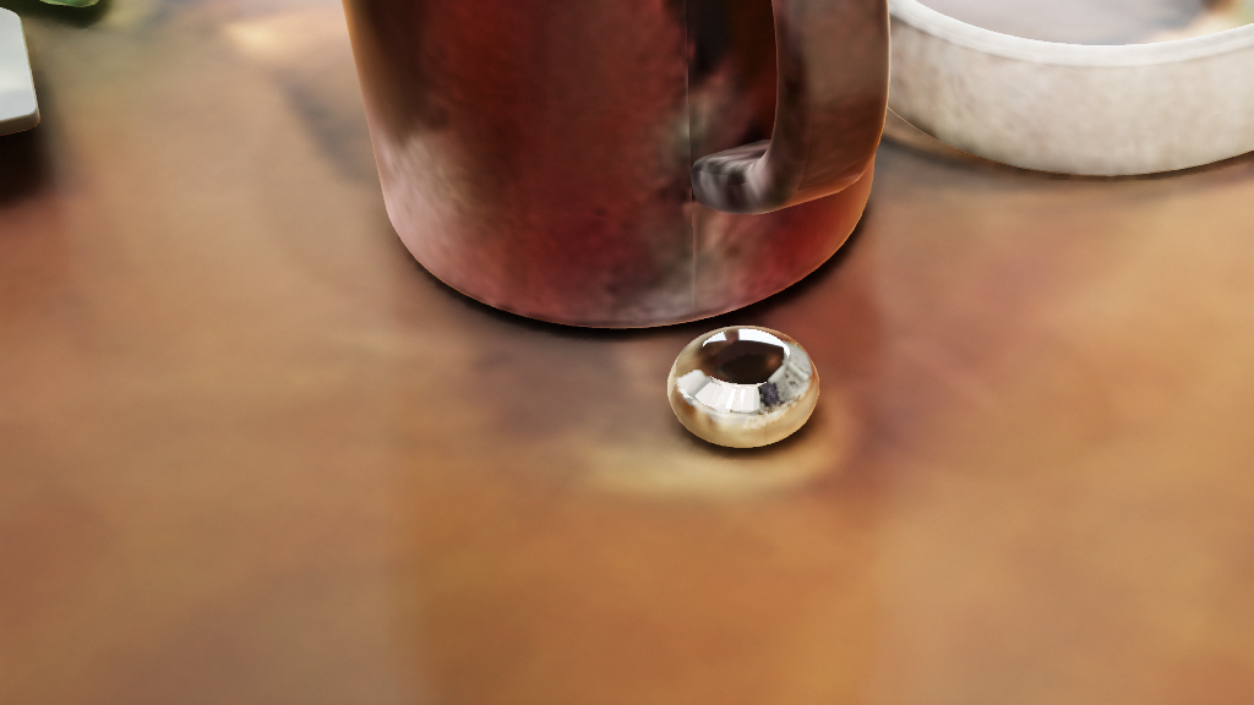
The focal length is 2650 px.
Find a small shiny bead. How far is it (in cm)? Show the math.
Location: (736, 393)
Edge pixels: (667, 386), (819, 386)
Apparent size = 819 - 667 = 152 px
Real size ≈ 1.8 cm
Distance from the camera = focal length · real size / apparent size = 2650 · 1.8 / 152 = 31.4 cm
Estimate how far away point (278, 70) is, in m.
0.39
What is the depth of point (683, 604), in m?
0.30
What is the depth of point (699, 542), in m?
0.31
